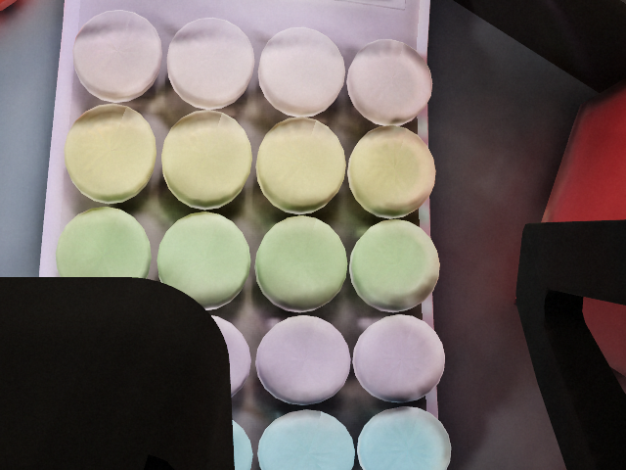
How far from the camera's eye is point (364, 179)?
0.16 metres

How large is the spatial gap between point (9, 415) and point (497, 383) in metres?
0.16

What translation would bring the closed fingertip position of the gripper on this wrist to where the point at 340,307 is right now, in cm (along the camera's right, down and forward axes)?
(1.6, 1.0, 3.4)

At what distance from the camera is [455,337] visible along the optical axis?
0.601ft

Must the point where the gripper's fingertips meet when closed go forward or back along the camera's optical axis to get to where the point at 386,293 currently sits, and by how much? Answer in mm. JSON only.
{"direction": "forward", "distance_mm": 30}

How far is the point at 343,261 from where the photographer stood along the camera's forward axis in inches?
6.10

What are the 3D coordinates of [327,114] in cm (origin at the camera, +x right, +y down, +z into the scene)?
(0.3, -2.8, 17.0)

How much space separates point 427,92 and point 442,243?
0.04 m

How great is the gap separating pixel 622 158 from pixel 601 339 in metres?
0.04

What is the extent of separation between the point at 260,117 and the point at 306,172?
18 millimetres

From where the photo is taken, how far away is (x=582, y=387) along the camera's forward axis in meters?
0.10

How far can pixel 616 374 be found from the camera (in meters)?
0.19

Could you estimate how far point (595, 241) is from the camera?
9.3 centimetres

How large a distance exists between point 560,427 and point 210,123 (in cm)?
9.3

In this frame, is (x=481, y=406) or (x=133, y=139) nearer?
(x=133, y=139)

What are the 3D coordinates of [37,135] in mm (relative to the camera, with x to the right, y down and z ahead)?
(-65, -23, 174)

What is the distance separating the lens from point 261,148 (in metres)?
0.16

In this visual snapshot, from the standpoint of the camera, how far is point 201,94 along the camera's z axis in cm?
15.9

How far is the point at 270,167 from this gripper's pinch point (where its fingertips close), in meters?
0.04

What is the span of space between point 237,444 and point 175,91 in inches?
3.00

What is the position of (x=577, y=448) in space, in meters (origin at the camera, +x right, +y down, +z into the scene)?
(0.036, 0.029, 0.099)

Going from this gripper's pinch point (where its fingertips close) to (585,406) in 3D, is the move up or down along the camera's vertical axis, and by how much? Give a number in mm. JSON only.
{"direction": "down", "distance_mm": 17}

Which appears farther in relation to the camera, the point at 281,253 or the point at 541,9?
the point at 541,9

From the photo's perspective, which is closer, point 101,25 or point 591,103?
point 101,25

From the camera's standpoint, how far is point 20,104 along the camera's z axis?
0.575 ft
